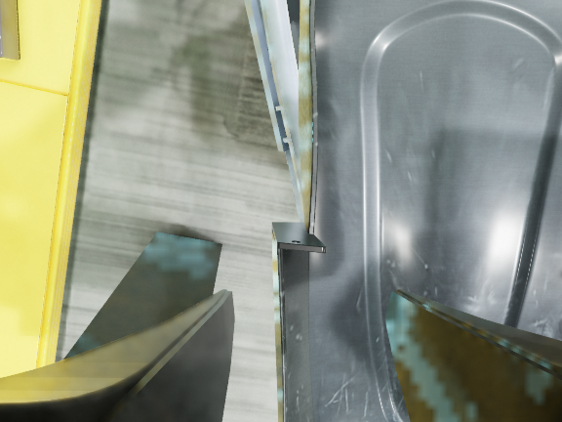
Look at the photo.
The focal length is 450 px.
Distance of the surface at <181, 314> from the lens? Approx. 8.0 cm.
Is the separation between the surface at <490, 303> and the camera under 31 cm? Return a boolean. True
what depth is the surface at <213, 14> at Approx. 87.9 cm.
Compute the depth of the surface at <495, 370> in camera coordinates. Approx. 6.2 cm.
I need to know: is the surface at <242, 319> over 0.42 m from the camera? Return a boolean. True
